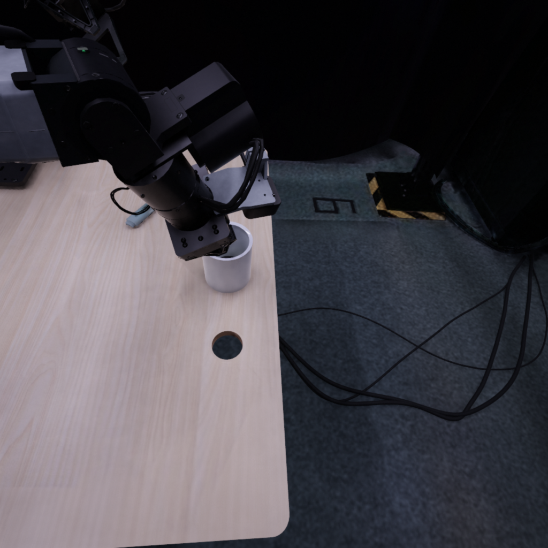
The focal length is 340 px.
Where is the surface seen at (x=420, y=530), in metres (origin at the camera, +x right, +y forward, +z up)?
(0.399, 0.921, -0.698)

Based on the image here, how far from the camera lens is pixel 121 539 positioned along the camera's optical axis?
391 mm

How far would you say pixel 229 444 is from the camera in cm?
45.8

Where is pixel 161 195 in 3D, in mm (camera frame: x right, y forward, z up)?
(-99, 299, 69)

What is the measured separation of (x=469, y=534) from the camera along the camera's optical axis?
925mm

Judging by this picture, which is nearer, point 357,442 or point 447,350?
point 357,442

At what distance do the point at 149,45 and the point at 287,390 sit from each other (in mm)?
1499

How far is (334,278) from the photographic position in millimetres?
1409

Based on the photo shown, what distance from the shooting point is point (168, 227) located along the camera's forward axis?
0.38 metres

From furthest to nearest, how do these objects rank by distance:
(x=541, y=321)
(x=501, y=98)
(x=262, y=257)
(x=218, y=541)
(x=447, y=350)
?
(x=501, y=98) > (x=541, y=321) > (x=447, y=350) > (x=218, y=541) > (x=262, y=257)

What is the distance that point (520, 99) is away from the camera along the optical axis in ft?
4.54

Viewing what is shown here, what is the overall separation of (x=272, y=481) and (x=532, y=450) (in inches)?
42.16

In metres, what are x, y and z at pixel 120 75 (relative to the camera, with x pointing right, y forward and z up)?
(-0.101, 0.223, 0.131)

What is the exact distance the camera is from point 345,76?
4.871ft

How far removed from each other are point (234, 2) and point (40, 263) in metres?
1.26

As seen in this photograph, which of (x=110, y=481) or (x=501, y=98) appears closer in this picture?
(x=110, y=481)

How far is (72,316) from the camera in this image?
551 millimetres

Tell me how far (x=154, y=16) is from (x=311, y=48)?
647mm

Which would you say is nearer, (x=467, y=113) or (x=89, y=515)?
(x=89, y=515)

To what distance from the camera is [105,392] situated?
1.593ft

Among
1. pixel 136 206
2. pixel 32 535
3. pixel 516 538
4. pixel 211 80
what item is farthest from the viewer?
pixel 516 538

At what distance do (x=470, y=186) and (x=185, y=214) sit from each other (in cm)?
179.3

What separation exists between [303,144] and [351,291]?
34.49 inches
